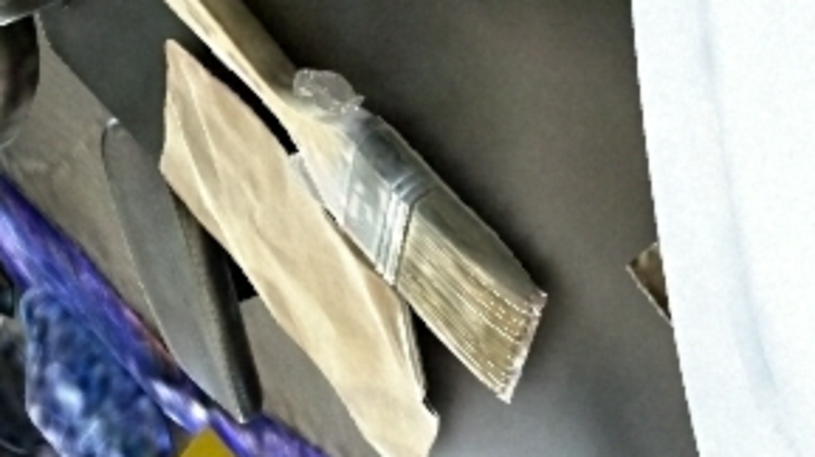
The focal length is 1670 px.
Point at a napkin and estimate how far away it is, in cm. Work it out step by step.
Location: (356, 354)
Edge pixels: (166, 85), (436, 435)
Size in pixels = √((436 - 166)² + (435 - 85)²) = 442 px
Physical size ≈ 16.7 cm
Depth = focal length × physical size / size in pixels = 1670 × 16.7 / 442 = 63.1 cm
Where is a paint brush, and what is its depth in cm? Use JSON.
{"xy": [373, 179], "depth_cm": 50.1}
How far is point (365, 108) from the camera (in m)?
0.513
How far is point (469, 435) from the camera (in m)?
0.580
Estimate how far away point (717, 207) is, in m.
0.275
